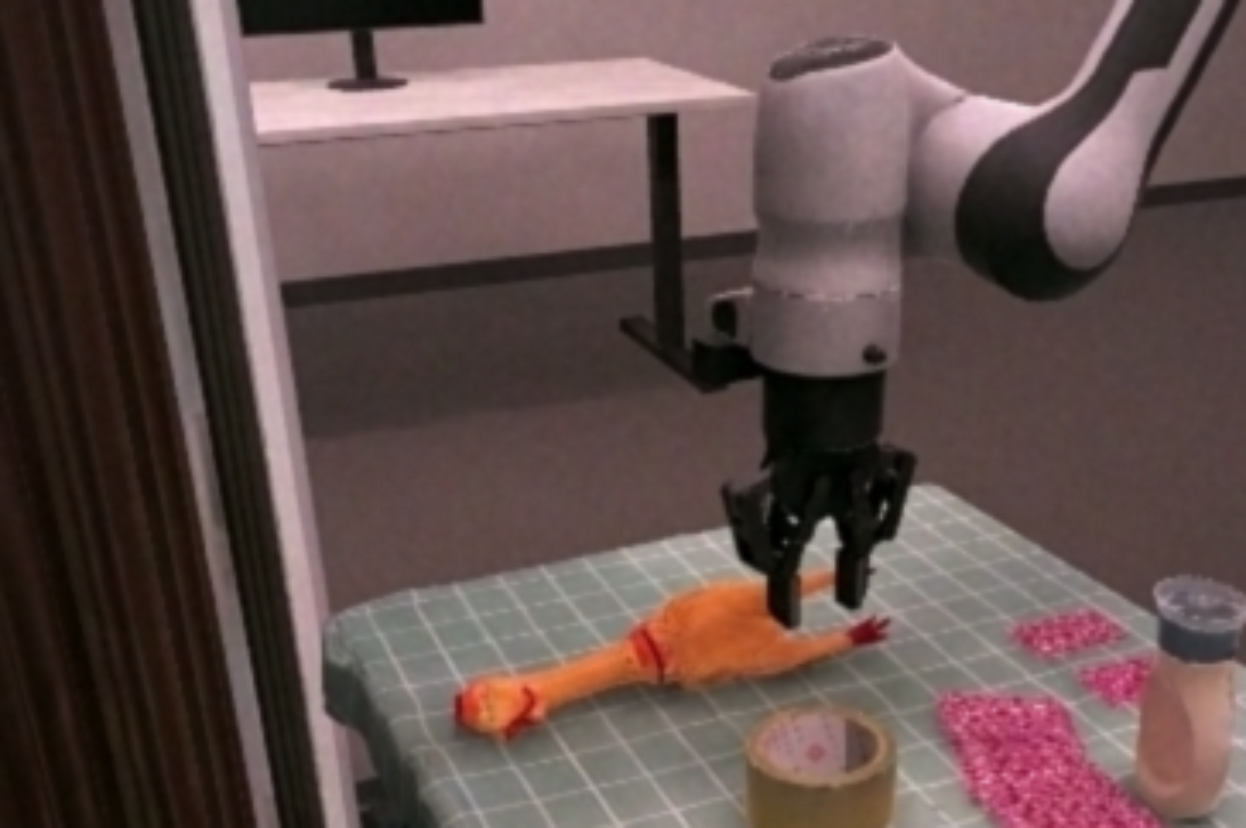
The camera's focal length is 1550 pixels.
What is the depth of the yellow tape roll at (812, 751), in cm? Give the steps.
Physical size ~ 9.4 cm
Edges: (747, 780), (896, 780)
Size in the image = 896 - 747 = 149 px
Distance from the camera = focal length * physical size / size in the image = 1550 * 9.4 / 149 = 97.8 cm
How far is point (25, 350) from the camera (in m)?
0.431
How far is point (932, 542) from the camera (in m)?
1.401
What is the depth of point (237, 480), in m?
1.537
